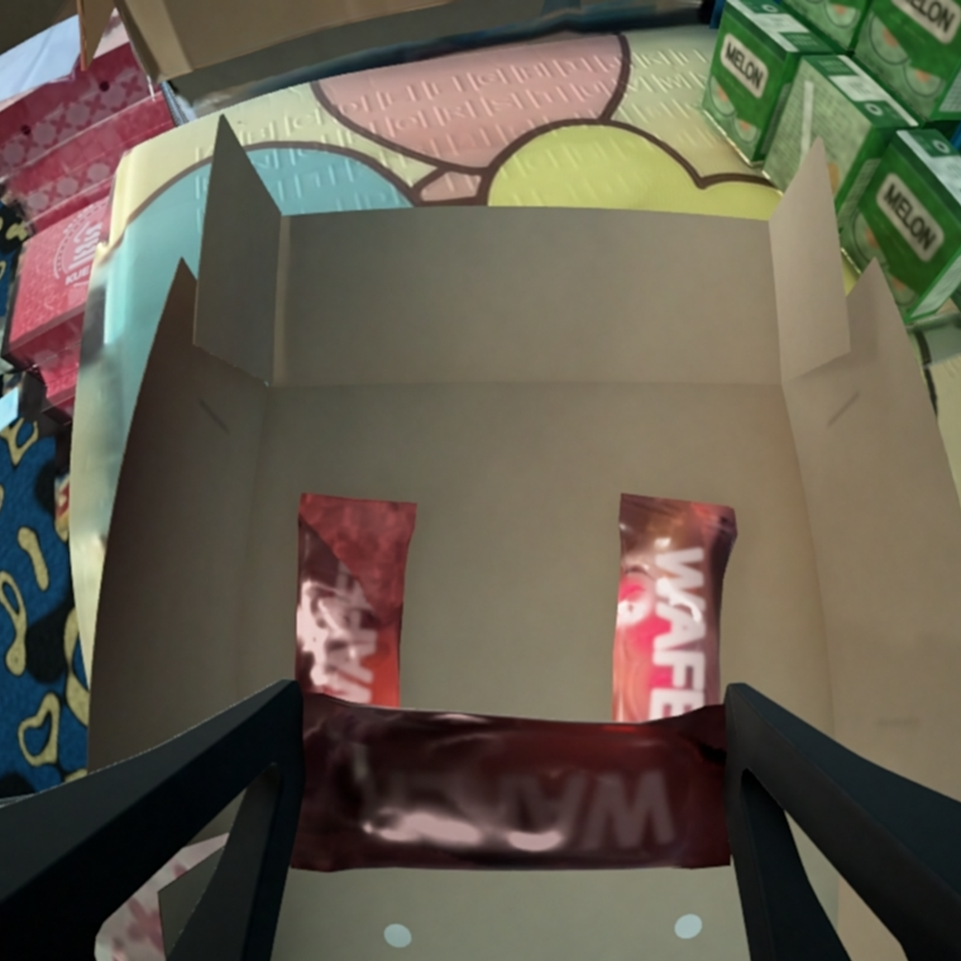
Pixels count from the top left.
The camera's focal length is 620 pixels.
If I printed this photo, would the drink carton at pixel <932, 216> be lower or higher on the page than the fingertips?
Higher.
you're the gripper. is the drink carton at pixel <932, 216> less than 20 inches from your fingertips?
Yes.
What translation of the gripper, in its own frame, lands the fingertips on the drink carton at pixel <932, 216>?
Right 6.1 inches, up 3.8 inches, forward 5.4 inches.
